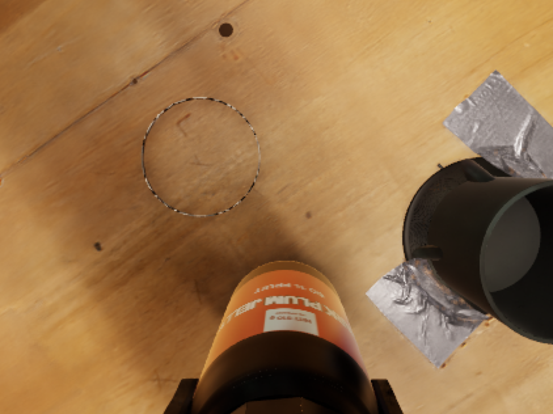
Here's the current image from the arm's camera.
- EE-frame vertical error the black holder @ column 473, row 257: 5.1 centimetres up
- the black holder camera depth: 17.2 centimetres
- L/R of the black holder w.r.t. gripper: right
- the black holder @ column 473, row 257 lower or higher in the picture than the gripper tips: higher
